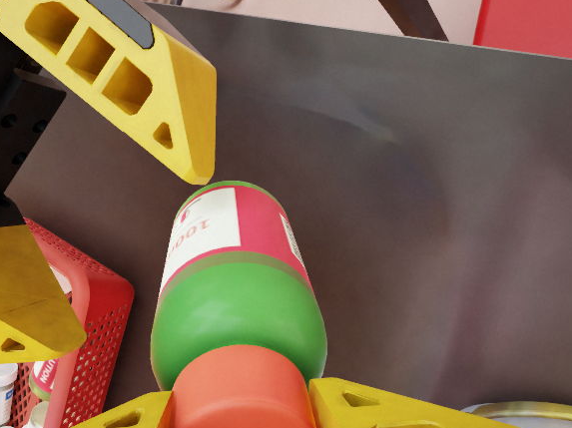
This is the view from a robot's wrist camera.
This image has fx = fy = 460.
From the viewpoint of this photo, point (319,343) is 10.1 centimetres away.
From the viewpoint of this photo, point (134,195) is 36.3 centimetres away.
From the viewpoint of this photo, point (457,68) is 25.0 centimetres away.
